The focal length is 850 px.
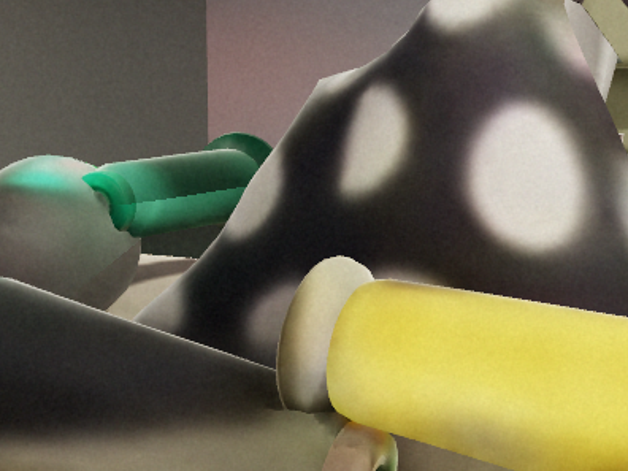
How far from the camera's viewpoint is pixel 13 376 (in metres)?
0.181

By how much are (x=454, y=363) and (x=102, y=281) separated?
0.587 ft

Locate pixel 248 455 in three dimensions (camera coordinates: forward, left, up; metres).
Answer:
(0.161, 0.012, -0.042)

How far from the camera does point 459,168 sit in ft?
0.630

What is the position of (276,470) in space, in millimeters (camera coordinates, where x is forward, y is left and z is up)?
(159, 7, -44)

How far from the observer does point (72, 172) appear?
0.313 meters

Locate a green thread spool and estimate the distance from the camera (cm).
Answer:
[164,181], 33.3 cm

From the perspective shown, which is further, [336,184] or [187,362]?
[336,184]

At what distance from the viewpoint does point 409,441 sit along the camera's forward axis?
0.661 feet

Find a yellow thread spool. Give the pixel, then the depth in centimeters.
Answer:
(581, 411), 13.5 centimeters

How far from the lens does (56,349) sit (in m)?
0.183

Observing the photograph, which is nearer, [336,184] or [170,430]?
[170,430]

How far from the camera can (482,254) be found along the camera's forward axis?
19.4 cm

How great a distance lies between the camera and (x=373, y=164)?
19.8 centimetres

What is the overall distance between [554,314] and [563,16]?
0.086 metres

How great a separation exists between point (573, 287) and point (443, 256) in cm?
3.2

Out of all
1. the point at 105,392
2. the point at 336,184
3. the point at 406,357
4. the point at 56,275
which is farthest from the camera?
the point at 56,275

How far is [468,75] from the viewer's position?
7.43 inches

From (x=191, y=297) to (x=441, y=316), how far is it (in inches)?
3.35
